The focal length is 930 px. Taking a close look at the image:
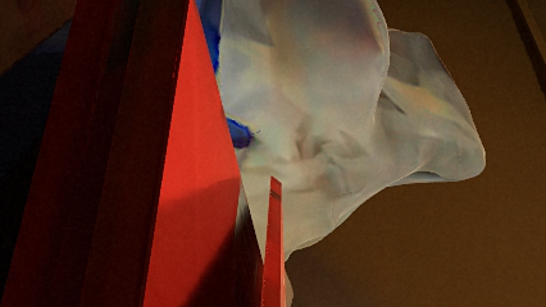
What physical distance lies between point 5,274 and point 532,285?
0.948 metres

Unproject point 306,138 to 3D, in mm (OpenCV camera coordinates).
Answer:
(17, -7, 463)

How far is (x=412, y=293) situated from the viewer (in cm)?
107.9

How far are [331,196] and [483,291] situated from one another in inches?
25.86

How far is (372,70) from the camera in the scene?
424 millimetres

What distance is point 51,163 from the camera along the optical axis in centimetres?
20.7

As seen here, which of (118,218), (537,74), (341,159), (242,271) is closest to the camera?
(118,218)

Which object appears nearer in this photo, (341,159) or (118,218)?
(118,218)

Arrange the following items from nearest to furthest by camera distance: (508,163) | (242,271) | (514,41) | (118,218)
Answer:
(118,218) < (242,271) < (508,163) < (514,41)

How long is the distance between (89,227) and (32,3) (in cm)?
143.4

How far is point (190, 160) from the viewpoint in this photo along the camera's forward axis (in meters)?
0.165

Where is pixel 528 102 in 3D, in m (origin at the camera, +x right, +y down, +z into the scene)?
(0.453, -0.090, 1.644)

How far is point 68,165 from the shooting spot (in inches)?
8.11

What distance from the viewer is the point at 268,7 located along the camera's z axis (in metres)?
0.446

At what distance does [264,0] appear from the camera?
447 millimetres

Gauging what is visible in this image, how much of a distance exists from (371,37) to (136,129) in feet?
0.936

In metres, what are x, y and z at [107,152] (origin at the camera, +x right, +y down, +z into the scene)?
(-0.034, 0.000, 0.192)

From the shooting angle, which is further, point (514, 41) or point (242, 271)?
point (514, 41)

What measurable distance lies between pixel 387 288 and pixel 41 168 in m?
0.916

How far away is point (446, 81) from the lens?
50.3 cm

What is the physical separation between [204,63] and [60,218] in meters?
0.052

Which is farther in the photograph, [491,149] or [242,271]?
[491,149]

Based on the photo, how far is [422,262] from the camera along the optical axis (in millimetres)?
1142
